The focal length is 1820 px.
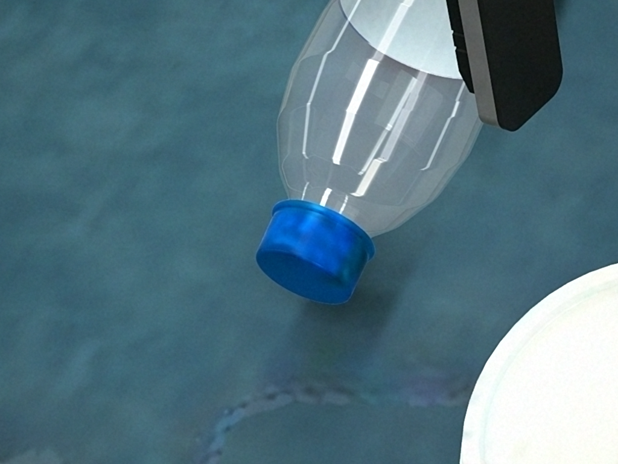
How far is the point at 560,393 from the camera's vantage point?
37.5cm

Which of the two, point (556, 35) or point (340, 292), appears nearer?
point (556, 35)

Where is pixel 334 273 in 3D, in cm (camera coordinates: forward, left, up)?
(51.7, -0.7, -1.2)

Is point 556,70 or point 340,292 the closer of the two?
point 556,70

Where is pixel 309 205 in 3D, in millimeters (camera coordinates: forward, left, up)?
(521, 0, 8)

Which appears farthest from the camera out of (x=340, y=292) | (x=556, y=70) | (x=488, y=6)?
(x=340, y=292)

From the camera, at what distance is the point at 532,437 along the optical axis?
0.372 meters

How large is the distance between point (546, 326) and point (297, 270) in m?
0.149

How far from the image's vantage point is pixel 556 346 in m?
0.382

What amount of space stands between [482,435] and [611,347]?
0.033 m

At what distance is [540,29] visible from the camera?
0.382 meters

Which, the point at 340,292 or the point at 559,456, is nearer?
the point at 559,456

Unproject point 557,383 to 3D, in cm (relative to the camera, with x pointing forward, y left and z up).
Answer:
(37.7, -5.2, -3.1)

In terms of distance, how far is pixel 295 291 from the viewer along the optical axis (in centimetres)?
54.0

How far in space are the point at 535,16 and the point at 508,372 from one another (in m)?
0.075

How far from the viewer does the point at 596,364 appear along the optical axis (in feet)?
1.233

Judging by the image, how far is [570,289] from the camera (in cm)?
38.6

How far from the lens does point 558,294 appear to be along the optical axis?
1.268ft

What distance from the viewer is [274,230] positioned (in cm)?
52.4

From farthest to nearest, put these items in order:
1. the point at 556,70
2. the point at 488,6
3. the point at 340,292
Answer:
the point at 340,292, the point at 556,70, the point at 488,6

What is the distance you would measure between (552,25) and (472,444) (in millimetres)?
90

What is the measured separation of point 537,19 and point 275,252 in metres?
0.159

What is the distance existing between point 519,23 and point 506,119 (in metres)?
0.021
